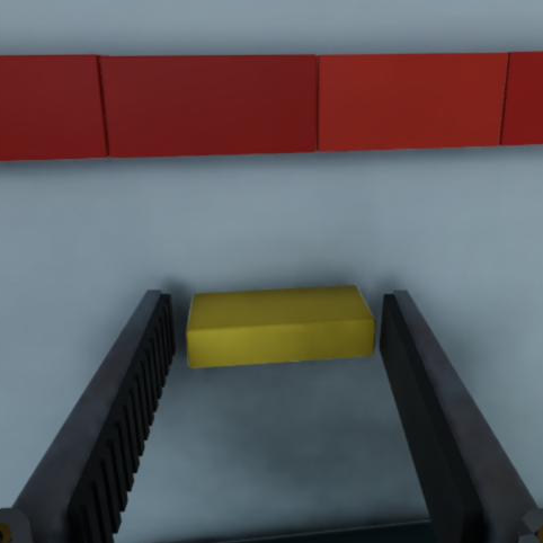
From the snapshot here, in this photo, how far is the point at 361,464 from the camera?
7.69 inches

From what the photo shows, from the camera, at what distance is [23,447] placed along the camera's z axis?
178 millimetres

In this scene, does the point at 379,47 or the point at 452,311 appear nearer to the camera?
the point at 379,47

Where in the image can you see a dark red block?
[202,87]

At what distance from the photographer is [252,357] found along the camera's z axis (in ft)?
0.464

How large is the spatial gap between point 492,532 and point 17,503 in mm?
77

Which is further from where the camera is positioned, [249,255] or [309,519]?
[309,519]

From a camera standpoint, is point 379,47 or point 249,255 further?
point 249,255

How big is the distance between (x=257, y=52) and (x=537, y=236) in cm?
11.6

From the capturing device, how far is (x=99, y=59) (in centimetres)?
10.8

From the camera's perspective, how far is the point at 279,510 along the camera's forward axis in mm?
202

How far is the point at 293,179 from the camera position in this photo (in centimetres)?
14.1

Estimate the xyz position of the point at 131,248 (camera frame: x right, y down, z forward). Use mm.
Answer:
(-45, -10, 147)

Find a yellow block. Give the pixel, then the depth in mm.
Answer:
(264, 311), 144 mm

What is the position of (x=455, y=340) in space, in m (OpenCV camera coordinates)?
(0.068, 0.021, 0.174)

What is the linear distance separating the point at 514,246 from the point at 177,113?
0.404 ft

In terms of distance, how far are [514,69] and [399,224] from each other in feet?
0.193

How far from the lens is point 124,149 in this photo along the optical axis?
119 mm

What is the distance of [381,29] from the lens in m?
0.121
